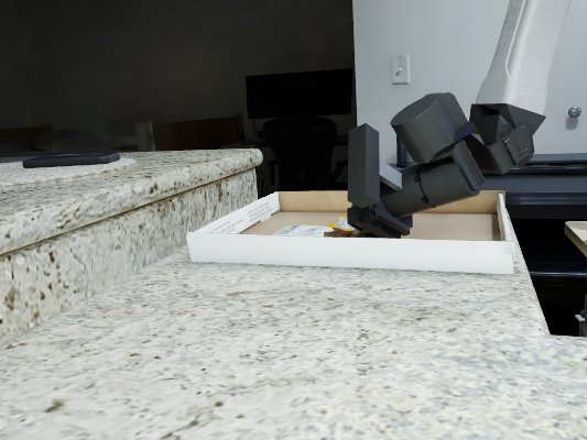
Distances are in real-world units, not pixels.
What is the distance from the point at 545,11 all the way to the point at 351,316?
0.394 metres

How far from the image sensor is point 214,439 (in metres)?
0.333

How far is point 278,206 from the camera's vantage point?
997 millimetres

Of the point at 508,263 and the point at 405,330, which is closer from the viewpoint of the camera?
the point at 405,330

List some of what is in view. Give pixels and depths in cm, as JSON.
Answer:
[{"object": "black phone", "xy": [77, 160], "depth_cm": 88.5}, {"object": "woven placemat", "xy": [28, 175], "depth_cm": 78.4}]

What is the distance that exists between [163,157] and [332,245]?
472 mm

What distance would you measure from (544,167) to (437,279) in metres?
1.387

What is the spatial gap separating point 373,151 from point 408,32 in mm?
1622

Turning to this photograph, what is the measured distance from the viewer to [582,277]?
159.5 centimetres

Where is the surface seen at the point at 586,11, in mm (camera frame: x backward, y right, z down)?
(-1844, 1032, -735)

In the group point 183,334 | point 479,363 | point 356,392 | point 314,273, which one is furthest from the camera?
point 314,273

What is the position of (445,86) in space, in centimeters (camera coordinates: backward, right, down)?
(-204.1, 58.9, -51.8)

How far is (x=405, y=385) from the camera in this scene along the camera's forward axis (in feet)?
1.243

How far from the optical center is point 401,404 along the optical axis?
35.6 cm

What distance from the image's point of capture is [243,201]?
3.354ft

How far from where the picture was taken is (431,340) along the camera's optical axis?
44.6 centimetres

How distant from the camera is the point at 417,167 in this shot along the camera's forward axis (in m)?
0.615

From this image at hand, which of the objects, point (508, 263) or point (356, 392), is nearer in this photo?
point (356, 392)
